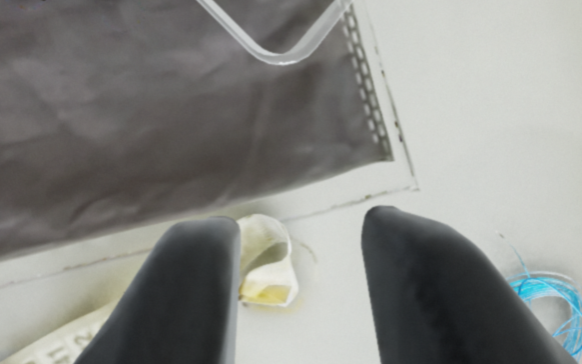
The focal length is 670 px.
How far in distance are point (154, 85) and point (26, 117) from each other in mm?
41

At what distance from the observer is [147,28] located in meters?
0.219

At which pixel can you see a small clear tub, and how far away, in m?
[333,14], 0.209 m

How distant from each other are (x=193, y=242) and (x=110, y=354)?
1.7cm

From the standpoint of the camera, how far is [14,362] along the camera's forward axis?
0.686ft

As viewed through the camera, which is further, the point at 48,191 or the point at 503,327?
the point at 48,191

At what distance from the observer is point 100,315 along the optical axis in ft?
0.686

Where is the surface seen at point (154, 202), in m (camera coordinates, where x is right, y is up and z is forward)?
(-0.043, -0.006, 0.210)

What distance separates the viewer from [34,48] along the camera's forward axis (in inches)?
8.33

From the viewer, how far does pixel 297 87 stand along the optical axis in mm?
221

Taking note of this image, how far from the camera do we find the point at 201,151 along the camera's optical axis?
216 millimetres

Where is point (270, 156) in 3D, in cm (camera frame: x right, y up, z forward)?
(-0.7, 0.8, 21.7)

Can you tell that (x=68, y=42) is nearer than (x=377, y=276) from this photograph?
No

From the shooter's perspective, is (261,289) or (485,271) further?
(261,289)

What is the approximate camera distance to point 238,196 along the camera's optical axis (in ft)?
0.699

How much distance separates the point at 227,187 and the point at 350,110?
4.8cm

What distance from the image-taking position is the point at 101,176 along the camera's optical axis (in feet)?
0.689

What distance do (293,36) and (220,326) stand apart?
0.549 feet
